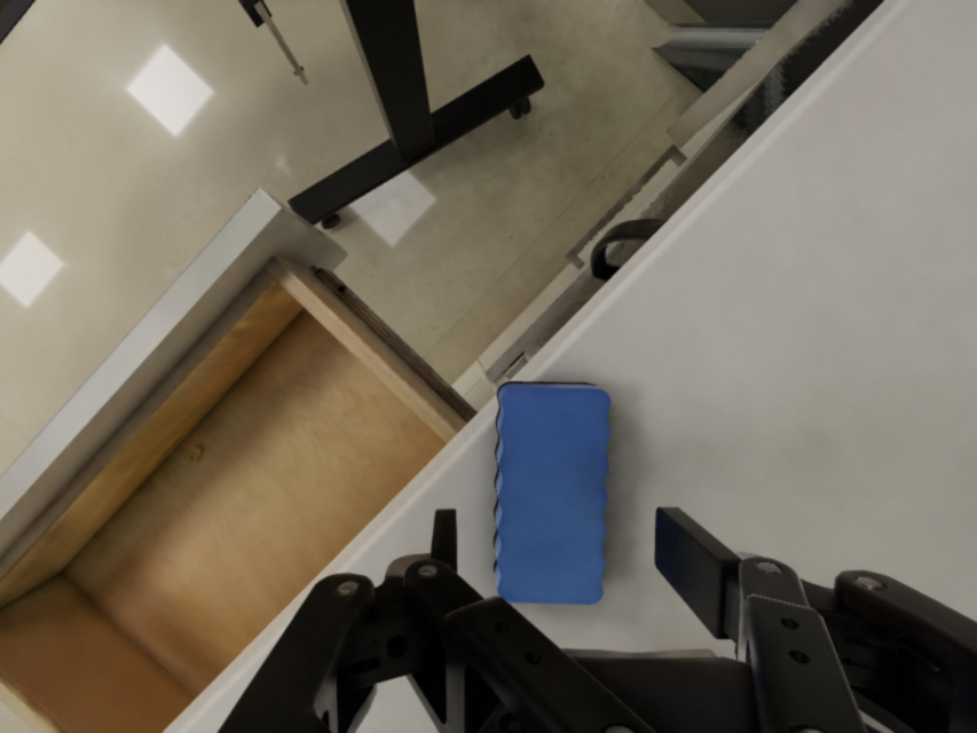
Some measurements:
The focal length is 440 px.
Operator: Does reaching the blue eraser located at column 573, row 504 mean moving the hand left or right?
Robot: Right
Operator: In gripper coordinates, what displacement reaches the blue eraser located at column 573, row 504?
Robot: Right 2.2 cm, down 1.3 cm, forward 5.1 cm
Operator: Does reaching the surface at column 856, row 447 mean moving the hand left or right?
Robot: Right
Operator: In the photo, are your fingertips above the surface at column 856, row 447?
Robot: No
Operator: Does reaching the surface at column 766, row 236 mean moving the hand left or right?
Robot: Right
